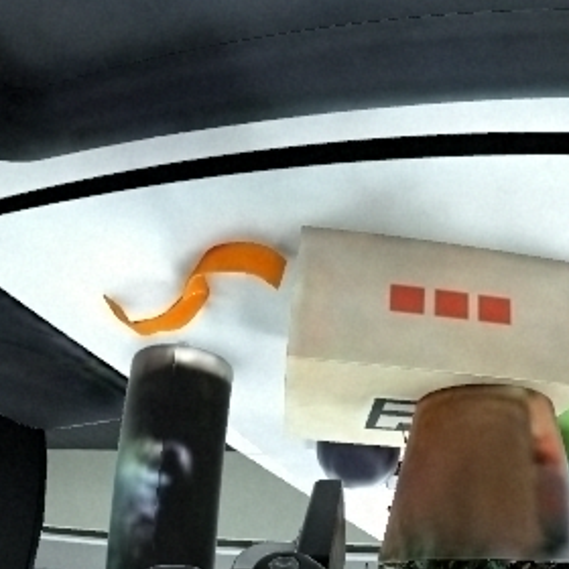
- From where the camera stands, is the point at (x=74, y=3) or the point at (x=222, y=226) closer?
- the point at (x=74, y=3)
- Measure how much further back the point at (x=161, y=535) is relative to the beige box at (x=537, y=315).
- 96 millimeters
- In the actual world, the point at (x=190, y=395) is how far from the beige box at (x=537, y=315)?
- 223 millimeters
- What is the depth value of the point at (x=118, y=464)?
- 397 millimeters
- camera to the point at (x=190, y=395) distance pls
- 404 millimeters
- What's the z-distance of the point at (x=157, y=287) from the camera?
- 352 millimeters
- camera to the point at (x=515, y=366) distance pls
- 257 millimeters
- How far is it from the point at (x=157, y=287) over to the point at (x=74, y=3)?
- 199 millimeters
